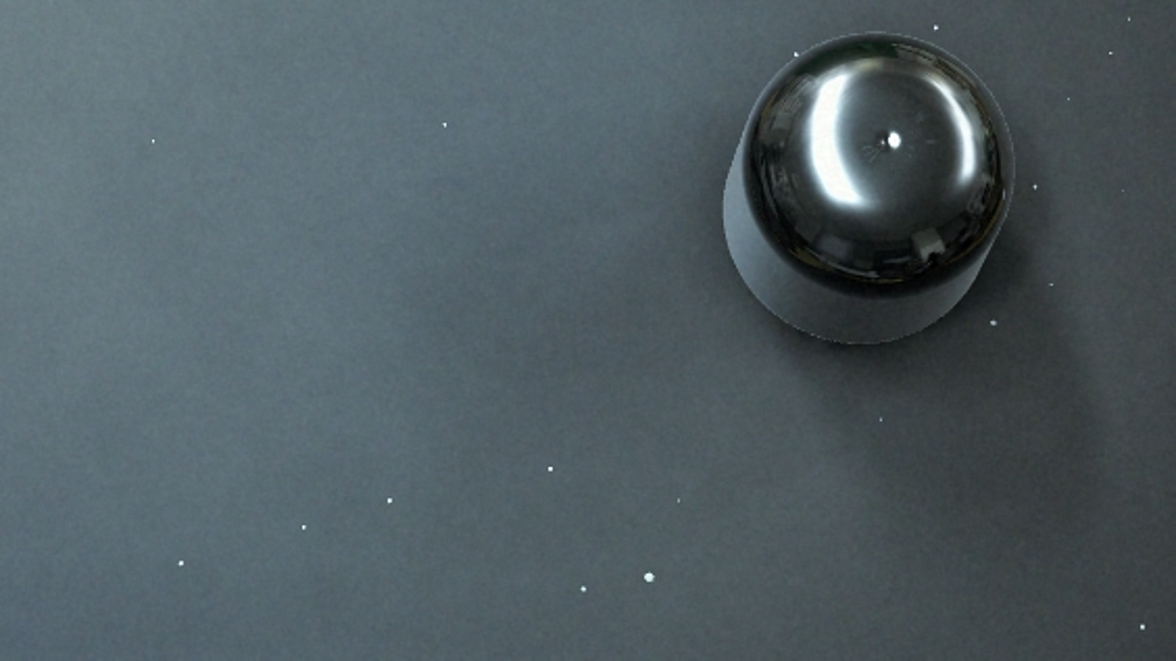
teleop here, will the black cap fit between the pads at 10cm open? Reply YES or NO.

YES.

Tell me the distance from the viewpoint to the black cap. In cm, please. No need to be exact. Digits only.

64

